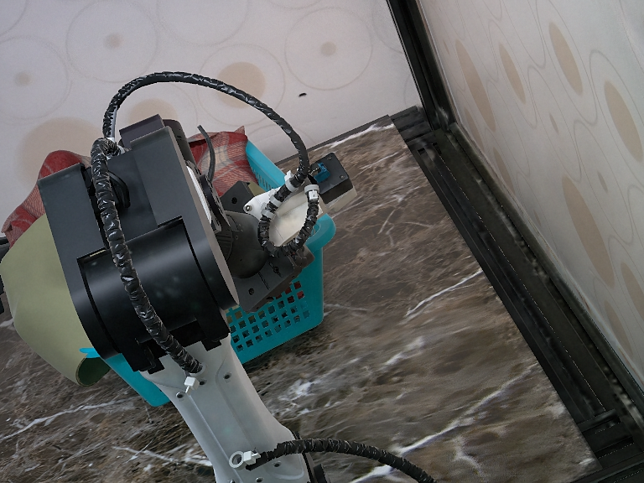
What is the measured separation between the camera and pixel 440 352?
1427 mm

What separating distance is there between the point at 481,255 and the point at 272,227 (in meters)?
0.323

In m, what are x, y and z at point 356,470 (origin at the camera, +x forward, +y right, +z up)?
(1.333, 0.030, -0.197)

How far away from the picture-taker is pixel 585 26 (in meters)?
1.026

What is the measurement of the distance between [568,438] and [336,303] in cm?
35.3

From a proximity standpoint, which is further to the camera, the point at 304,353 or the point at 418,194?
the point at 418,194

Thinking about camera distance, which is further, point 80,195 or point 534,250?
point 534,250

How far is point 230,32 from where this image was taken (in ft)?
5.880

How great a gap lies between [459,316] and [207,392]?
1.653 ft

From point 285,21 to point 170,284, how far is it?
91.3 centimetres

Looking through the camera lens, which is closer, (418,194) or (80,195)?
(80,195)

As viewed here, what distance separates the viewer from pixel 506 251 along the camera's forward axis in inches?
63.21

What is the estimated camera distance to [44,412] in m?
1.576

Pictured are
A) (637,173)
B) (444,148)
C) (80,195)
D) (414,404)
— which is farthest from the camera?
(444,148)

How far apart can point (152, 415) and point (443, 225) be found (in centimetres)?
35.8

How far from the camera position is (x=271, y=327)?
1.470 meters

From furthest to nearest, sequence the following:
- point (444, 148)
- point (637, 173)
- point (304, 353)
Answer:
point (444, 148)
point (304, 353)
point (637, 173)

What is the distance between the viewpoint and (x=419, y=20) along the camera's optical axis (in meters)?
1.794

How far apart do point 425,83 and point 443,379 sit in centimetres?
53.9

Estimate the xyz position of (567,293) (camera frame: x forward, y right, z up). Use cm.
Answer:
(151.0, 24.0, -5.1)

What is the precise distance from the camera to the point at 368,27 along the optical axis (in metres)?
1.823

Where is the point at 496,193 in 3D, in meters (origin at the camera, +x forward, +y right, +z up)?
(1.703, 0.193, 0.053)

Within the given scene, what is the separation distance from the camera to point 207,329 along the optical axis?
37.72 inches
